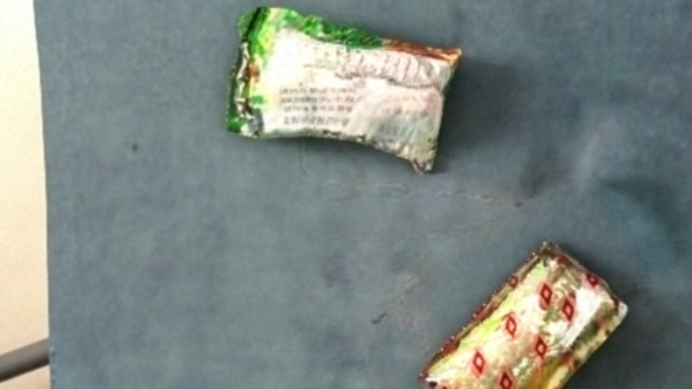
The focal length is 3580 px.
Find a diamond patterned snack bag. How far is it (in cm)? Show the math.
Location: (546, 292)
Endpoints: (481, 307), (563, 385)
Size in the image = sqrt((563 - 481)^2 + (385 - 307)^2) = 113 px
Real size: about 8.9 cm
Depth = focal length * real size / size in the image = 3580 * 8.9 / 113 = 282.0 cm
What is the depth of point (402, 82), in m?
2.808
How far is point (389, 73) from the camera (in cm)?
280.6
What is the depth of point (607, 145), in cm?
283.2
